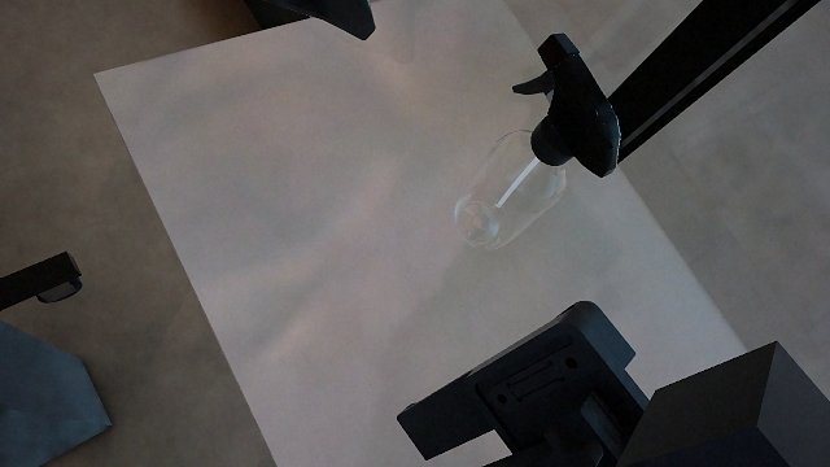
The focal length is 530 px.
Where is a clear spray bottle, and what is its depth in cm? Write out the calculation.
Pixel: (511, 205)
Edge pixels: (480, 164), (535, 220)
Apparent span = √((535 - 480)² + (220 - 164)²) = 78 px
Real span ≈ 5.8 cm
Distance from the camera = focal length · real span / apparent span = 530 · 5.8 / 78 = 39.4 cm
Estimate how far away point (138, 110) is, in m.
0.437
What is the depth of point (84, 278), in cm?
106.1
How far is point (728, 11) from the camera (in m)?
0.434
